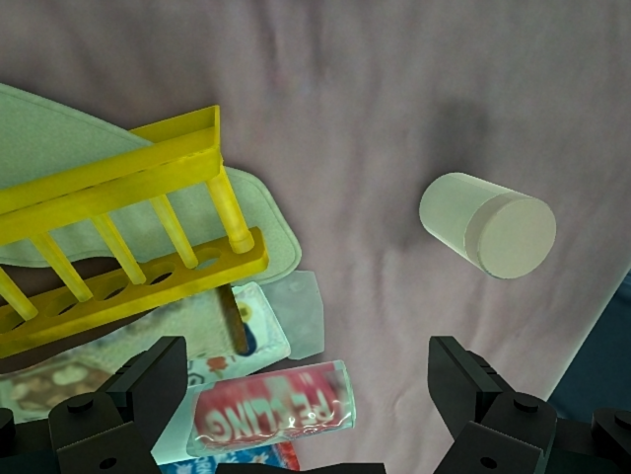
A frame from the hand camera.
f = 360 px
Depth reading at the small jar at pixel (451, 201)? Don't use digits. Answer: Two hundred thirty-two millimetres
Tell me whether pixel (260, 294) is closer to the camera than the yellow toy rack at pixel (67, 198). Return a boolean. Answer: False
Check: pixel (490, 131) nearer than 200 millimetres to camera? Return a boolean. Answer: False
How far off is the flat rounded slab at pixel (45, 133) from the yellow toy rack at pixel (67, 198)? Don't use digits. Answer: Ninety-six millimetres
